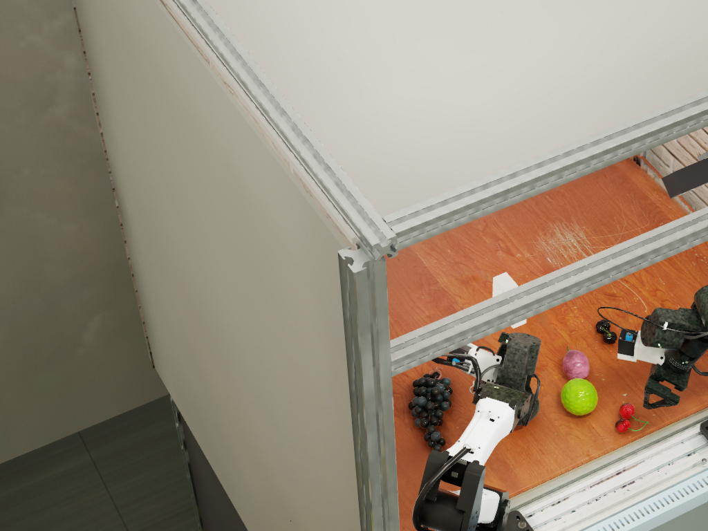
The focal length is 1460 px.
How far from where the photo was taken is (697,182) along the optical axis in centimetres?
200.1

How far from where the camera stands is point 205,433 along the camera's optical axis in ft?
9.367

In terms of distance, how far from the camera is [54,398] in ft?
12.407

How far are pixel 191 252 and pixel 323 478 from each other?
1.528 ft

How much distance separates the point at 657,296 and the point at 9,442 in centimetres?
173.8

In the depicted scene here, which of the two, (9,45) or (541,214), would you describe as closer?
(9,45)

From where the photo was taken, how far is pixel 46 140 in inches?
128.47

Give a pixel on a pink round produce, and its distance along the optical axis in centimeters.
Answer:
(574, 364), 290.7 centimeters

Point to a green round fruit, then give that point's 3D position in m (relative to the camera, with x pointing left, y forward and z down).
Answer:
(585,399), at (-0.448, 2.831, 0.260)

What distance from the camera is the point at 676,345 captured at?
260.3 cm

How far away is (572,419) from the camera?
2.874 metres

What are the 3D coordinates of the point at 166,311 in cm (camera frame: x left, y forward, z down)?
(35.1, 274.6, 8.6)

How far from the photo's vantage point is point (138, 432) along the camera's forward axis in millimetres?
3889

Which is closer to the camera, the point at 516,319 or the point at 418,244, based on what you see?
the point at 516,319

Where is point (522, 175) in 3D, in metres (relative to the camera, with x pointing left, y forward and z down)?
(-0.188, 1.630, -0.101)

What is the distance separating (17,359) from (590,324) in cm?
145.7

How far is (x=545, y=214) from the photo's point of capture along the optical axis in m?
3.297

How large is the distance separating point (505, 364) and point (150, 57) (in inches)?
32.66

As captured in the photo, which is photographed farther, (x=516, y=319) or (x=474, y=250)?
(x=474, y=250)
